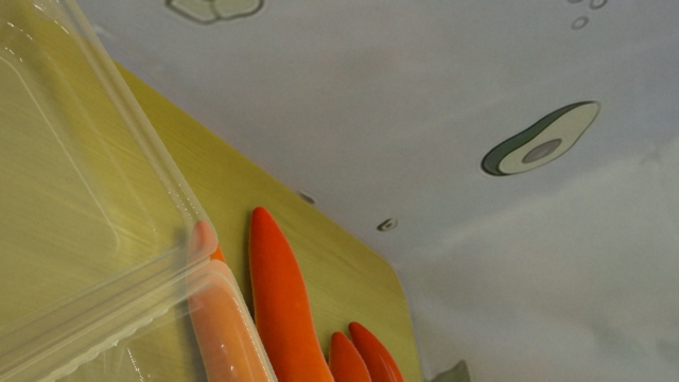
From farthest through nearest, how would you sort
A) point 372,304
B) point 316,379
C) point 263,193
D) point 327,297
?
point 372,304, point 327,297, point 263,193, point 316,379

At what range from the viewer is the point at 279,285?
0.397m

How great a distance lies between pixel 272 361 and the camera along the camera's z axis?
0.371 meters

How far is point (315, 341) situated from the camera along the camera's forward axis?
38.6 cm

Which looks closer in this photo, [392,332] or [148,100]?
[148,100]

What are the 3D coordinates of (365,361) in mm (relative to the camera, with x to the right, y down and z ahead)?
(19, 127, 512)

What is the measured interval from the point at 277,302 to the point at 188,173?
0.092 meters

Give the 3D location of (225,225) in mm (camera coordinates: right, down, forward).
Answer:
(-70, 21, 418)

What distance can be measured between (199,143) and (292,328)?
129 mm

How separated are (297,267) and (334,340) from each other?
3.77 inches

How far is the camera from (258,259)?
0.411 meters

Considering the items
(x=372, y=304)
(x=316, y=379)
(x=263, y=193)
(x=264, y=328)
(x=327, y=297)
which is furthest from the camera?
(x=372, y=304)

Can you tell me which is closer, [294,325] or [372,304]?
[294,325]

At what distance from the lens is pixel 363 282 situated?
589mm

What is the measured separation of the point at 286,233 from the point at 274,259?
0.082m

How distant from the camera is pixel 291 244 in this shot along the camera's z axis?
489 millimetres

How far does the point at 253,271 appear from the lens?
0.411 metres

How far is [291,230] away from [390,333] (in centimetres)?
16.7

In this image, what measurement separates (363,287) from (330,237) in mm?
59

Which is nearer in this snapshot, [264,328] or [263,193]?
[264,328]

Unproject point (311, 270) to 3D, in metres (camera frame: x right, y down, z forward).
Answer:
(-0.021, 0.058, 0.505)

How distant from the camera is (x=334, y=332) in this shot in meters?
0.491

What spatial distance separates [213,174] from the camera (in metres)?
0.426
